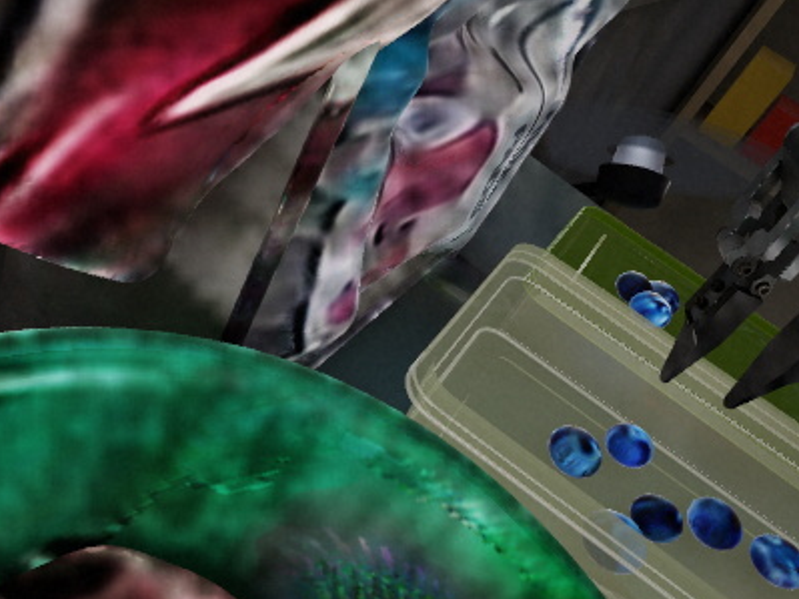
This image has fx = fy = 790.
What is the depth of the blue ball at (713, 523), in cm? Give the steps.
Actual size ≈ 2.3 cm
Edge pixels: (699, 539), (730, 507)
Size in the image = sqrt((730 - 699)^2 + (539 - 507)^2) = 45 px
Depth = focal length * actual size / size in the image = 790 * 2.3 / 45 = 40.4 cm
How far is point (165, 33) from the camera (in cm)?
14.8
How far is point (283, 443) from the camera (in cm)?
21.8
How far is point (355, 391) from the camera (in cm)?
21.8
